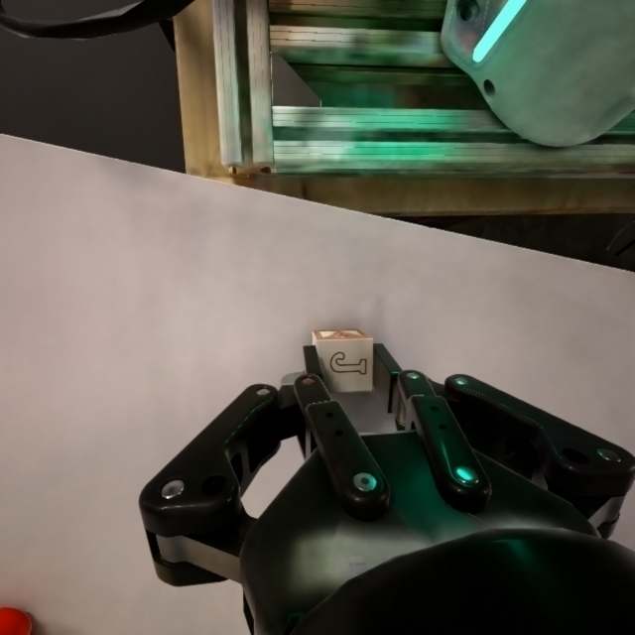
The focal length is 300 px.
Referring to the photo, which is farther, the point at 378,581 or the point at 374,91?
the point at 374,91

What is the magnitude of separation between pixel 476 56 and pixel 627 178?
7.79 inches

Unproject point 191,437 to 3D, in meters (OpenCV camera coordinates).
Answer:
(-0.079, 0.075, 0.191)

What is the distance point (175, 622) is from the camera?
20.7 centimetres

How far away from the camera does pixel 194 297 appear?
7.10 inches

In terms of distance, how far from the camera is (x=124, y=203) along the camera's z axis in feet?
0.559

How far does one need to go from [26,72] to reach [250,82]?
57.03 inches

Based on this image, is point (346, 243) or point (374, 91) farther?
point (374, 91)

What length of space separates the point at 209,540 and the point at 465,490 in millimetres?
62

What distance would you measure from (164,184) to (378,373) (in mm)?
157

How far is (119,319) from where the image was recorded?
0.178 meters

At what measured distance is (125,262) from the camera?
17.4cm

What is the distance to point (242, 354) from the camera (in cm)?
18.7

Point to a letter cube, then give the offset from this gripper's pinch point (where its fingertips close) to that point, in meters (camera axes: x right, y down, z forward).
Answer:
(337, 350), offset (-0.003, -0.007, -0.015)

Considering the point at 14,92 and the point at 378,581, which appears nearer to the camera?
the point at 378,581

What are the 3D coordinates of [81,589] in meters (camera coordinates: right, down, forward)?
(-0.152, 0.176, 0.197)

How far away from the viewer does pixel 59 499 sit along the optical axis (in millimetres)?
188

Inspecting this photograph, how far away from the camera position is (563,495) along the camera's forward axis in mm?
84
